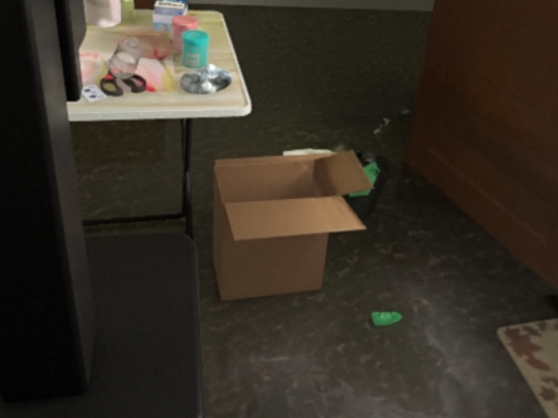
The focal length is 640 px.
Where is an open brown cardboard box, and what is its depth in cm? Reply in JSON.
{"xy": [271, 204], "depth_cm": 173.0}
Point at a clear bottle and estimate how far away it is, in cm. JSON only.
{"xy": [121, 62], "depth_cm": 143.1}
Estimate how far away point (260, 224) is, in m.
1.686
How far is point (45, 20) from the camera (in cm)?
90.9
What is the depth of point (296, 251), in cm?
186.2
